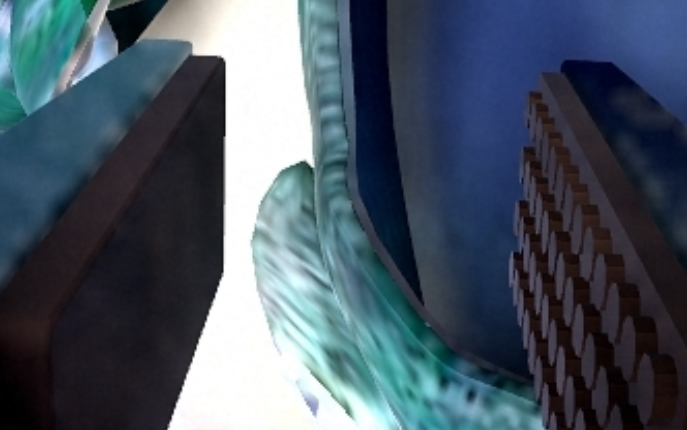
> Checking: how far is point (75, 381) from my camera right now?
Its depth is about 2.1 in.
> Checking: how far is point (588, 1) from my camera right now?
Its depth is about 4.5 in.
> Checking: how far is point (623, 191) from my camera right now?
Its depth is about 2.6 in.
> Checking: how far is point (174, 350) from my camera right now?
Its depth is about 3.1 in.
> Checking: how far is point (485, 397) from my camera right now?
Its depth is about 3.9 in.
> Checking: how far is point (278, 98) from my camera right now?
Its depth is about 6.8 in.
